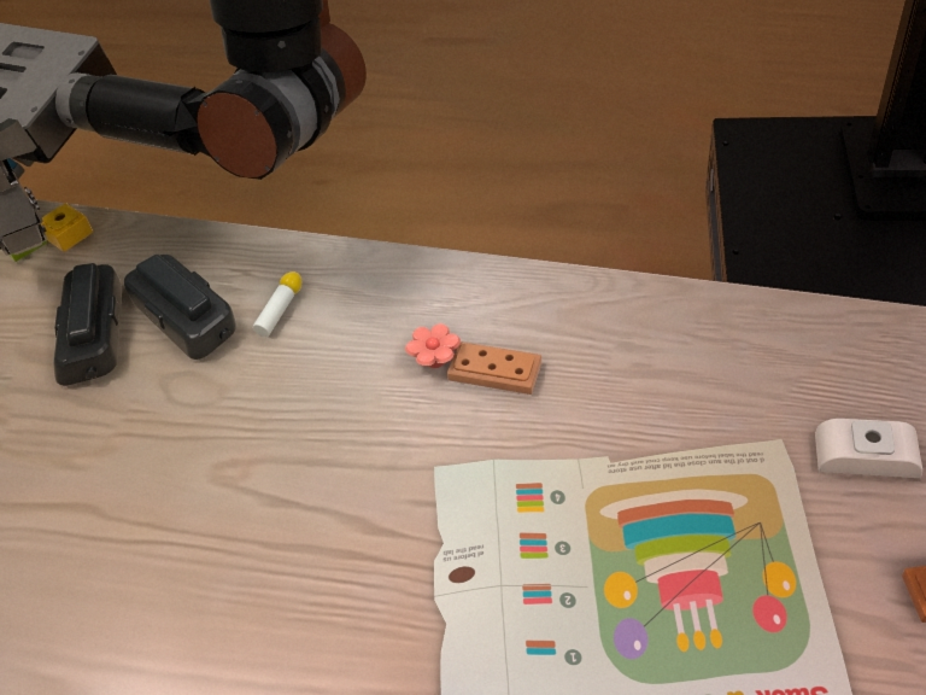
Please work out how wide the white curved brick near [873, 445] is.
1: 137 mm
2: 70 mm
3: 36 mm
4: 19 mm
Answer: 3
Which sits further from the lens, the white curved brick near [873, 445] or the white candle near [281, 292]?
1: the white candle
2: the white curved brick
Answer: 1
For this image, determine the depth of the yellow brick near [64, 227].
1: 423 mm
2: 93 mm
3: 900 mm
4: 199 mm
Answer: 3
